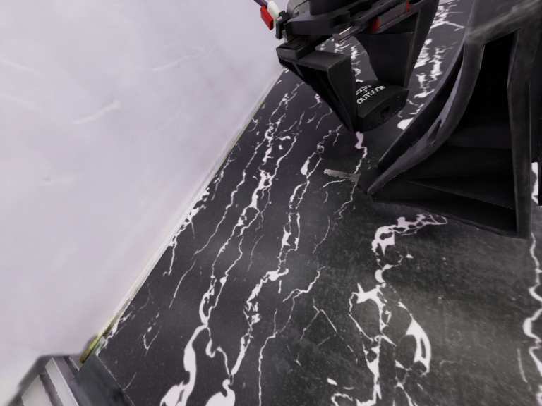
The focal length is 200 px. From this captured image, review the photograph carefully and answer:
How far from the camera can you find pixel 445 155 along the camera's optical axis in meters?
0.098

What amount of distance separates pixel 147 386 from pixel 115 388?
0.154 ft

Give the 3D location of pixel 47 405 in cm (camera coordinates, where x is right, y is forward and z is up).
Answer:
(-23.2, 20.4, -21.0)

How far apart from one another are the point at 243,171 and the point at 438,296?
25.3 centimetres

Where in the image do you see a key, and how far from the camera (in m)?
(365, 180), 0.165 m

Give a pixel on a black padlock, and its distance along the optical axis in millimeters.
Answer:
(372,101), 195 millimeters

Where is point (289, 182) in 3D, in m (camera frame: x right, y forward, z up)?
(0.024, 0.251, 0.026)

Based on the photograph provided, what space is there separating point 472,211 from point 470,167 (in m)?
0.028

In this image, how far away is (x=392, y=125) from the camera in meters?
0.243

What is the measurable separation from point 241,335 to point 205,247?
0.357ft

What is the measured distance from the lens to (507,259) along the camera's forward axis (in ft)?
0.451

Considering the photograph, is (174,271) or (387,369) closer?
(387,369)

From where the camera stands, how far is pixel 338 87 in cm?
17.2

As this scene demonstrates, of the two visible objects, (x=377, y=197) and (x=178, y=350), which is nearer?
(x=377, y=197)

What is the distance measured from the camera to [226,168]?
31.8cm

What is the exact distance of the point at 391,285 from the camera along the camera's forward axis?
0.153 meters

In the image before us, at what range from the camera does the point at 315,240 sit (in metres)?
0.196

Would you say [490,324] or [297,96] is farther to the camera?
[297,96]

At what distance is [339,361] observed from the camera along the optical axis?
0.457 ft
